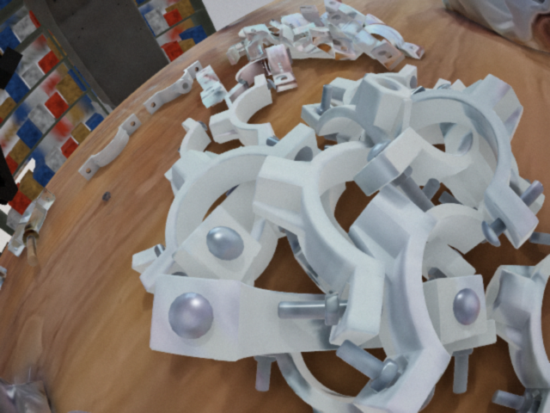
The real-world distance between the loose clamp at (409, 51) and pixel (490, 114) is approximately 15.3cm.
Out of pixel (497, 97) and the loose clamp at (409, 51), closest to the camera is pixel (497, 97).
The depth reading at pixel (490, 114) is 6.5cm.
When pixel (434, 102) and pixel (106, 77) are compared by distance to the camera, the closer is pixel (434, 102).
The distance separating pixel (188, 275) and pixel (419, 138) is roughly 9.6cm.
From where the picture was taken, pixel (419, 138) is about 7.1cm away.
